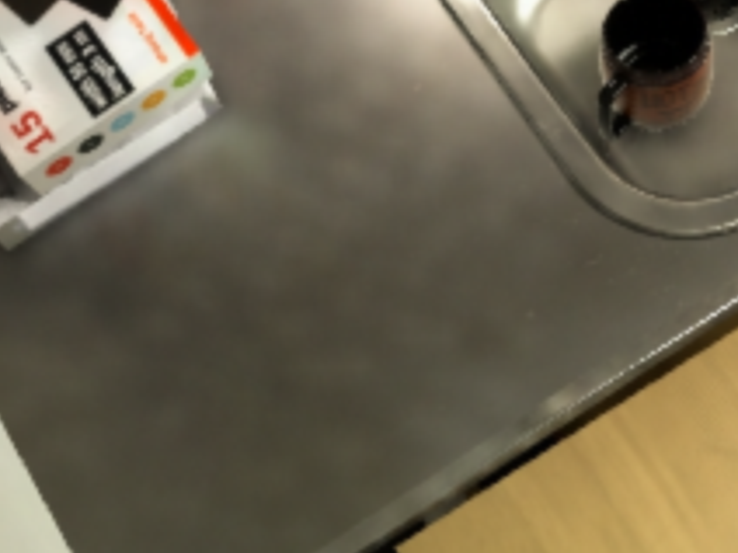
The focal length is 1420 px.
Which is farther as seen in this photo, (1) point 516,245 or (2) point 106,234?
(2) point 106,234

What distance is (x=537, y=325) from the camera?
103.7 cm

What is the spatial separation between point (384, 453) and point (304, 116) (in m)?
0.279

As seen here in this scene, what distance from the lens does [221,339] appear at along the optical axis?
1083 millimetres

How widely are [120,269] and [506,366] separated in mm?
310

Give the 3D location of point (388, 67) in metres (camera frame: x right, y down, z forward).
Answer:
(0.015, -0.166, 1.128)

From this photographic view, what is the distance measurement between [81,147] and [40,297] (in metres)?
0.125

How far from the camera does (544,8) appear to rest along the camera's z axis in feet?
4.200

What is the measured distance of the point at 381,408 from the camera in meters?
1.042

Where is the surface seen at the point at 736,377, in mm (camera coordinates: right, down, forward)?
(260, 72, 991)

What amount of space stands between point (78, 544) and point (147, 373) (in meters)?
0.131

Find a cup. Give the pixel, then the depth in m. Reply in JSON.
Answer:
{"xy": [673, 57], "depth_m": 1.236}

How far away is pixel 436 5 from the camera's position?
1137 millimetres

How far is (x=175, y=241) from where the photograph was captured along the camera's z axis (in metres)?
1.116

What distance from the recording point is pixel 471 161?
1.088 meters

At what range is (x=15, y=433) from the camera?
3.585 feet
